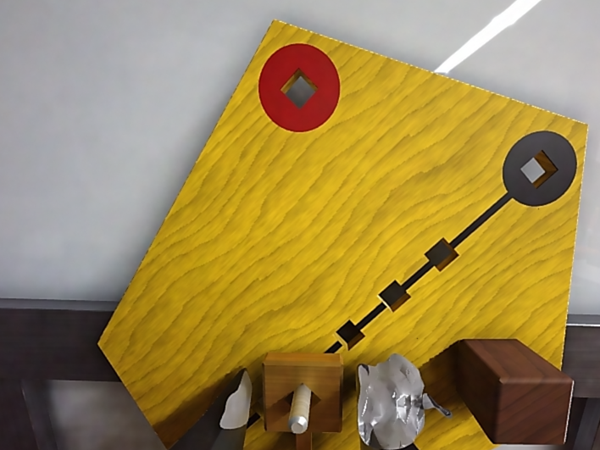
1. How far off is the point at (38, 88) from whoever took this picture? (Unit: centimeters)
It's about 11.0 centimeters away.
2. How far off is the point at (573, 227) from whoever took this picture? (Unit: centimeters)
It's about 9.8 centimeters away.
3. How far off is the point at (375, 185) from whoever took this picture? (Unit: centimeters)
It's about 9.7 centimeters away.
